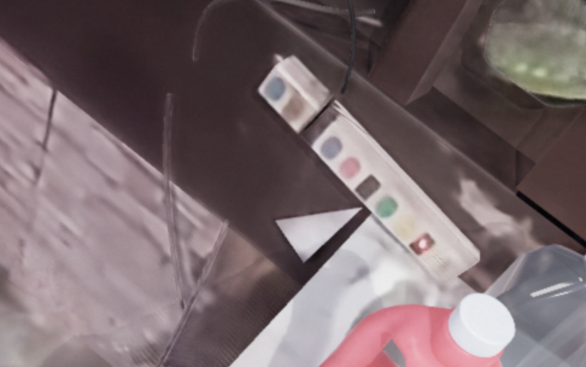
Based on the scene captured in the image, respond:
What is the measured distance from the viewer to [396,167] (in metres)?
0.813

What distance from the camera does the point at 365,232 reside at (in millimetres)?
845

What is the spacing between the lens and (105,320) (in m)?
1.349

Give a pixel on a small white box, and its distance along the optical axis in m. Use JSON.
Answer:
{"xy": [296, 79], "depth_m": 0.815}

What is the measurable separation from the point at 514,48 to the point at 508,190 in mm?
138

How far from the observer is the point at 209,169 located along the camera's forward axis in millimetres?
1003

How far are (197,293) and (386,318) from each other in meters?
0.643

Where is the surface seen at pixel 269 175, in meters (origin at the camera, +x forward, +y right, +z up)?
(0.948, -0.027, 0.009)

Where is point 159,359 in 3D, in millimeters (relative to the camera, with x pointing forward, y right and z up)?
(1288, -215, -285)

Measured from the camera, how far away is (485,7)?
76.0cm

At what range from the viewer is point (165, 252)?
1.149 metres

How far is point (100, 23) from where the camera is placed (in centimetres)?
97.7

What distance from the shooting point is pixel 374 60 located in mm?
829

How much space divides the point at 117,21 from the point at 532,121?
0.493m
